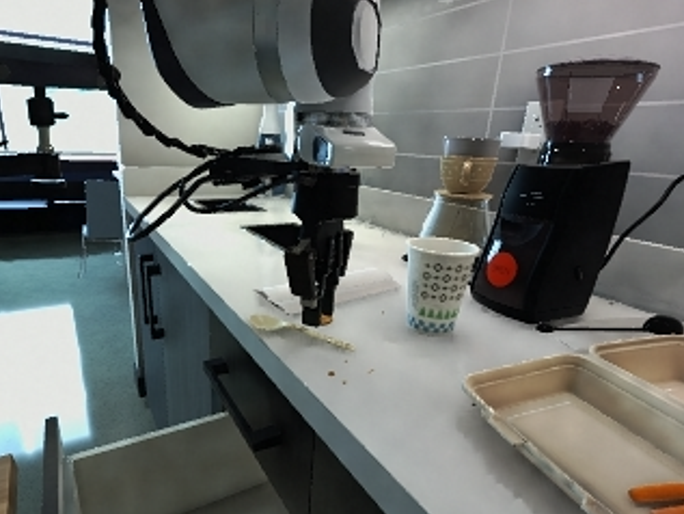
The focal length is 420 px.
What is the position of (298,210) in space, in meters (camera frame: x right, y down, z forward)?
(-0.049, -0.047, 0.437)

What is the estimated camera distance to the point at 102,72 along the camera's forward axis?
0.36 m

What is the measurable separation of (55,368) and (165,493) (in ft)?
5.06

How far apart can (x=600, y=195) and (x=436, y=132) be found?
51.5 centimetres

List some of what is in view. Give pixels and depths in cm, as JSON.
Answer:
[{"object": "patterned paper cup", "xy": [439, 273], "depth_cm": 51.6}, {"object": "pale yellow spoon", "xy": [260, 322], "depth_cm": 53.4}, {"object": "black coffee grinder", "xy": [577, 176], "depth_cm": 56.6}]

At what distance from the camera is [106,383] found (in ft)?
5.74

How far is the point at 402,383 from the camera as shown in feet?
1.43

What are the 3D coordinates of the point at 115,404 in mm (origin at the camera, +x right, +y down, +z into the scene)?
(-956, 621, 1615)

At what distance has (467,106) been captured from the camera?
38.10 inches

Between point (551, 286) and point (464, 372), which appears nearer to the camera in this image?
point (464, 372)

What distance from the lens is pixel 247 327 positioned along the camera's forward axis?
0.53 metres

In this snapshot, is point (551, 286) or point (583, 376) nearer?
point (583, 376)

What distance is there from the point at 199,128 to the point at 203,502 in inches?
50.34

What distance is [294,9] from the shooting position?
291 mm

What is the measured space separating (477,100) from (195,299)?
725mm

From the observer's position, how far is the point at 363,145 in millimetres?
368

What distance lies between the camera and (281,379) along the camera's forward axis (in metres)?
0.46

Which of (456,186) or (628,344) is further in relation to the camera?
(456,186)
